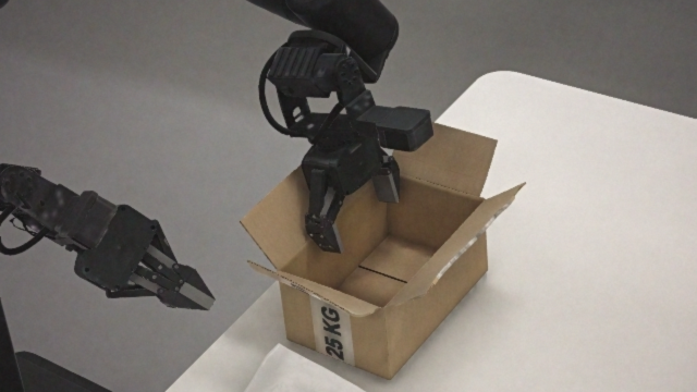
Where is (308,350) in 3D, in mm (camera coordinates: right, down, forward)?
(-45, 173, 1617)

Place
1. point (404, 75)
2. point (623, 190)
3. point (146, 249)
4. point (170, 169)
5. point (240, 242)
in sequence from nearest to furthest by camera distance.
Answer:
point (146, 249)
point (623, 190)
point (240, 242)
point (170, 169)
point (404, 75)

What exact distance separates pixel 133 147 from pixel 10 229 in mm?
385

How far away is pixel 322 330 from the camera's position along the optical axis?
5.193ft

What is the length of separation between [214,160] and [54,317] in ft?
2.00

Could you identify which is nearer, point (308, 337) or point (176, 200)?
point (308, 337)

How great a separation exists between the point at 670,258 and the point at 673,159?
20.7cm

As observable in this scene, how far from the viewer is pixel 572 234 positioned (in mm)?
1758

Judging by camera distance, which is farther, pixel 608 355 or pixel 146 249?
pixel 608 355

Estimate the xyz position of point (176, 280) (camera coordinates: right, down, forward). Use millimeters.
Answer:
(-171, 84, 1430)

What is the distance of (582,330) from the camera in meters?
1.62

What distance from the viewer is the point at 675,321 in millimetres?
1620

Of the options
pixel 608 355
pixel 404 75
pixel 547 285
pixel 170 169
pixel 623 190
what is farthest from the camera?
pixel 404 75

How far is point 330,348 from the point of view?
5.224ft

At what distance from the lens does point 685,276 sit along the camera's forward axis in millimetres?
1683

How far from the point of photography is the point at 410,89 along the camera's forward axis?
11.686ft

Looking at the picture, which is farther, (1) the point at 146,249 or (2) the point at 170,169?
(2) the point at 170,169

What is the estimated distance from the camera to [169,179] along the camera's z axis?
3.32m

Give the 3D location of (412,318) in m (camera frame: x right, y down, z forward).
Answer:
(0.069, 0.134, 1.566)

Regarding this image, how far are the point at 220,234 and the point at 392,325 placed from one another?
1634 millimetres

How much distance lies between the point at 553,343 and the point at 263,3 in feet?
1.67

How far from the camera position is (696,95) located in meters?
3.45

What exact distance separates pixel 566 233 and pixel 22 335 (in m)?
1.49
